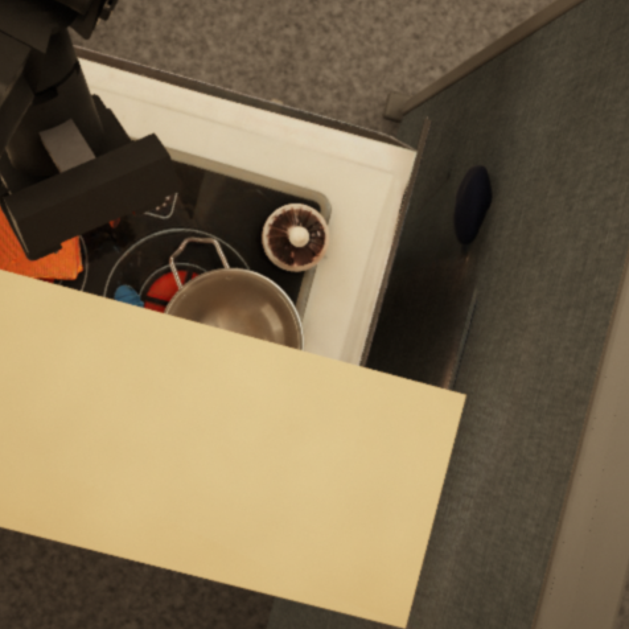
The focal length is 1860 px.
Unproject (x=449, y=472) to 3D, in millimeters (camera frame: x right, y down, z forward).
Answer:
(95, 111, 1307)

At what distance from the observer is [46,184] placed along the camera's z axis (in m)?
1.01

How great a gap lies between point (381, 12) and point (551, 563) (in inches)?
41.66

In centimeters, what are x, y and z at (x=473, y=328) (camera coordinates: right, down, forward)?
(11.6, 1.0, 135.4)

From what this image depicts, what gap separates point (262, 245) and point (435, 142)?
0.46m

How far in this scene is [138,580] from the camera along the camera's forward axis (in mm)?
1918

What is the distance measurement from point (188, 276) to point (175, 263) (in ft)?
0.04

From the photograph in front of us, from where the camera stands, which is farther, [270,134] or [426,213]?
[426,213]

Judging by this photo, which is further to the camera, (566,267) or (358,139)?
(358,139)

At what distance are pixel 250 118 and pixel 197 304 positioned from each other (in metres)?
0.14

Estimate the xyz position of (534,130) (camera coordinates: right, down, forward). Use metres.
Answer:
(0.157, -0.132, 1.333)

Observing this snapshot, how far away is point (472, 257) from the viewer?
1.42 m

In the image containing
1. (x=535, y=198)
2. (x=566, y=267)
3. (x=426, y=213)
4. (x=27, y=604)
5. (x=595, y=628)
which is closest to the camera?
(x=595, y=628)

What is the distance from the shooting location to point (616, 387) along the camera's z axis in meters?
1.01

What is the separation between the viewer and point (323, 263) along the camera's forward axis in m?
1.30

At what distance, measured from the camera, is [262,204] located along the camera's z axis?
50.90 inches

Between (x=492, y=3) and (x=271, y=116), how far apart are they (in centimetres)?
74.1

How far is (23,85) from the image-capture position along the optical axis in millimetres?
989

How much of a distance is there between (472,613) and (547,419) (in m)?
0.14

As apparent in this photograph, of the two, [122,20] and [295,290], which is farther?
[122,20]

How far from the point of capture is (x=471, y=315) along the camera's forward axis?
1.38 meters

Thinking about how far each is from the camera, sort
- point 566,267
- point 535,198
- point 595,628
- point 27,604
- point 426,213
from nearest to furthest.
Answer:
point 595,628, point 566,267, point 535,198, point 426,213, point 27,604

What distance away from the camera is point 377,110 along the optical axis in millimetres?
1960
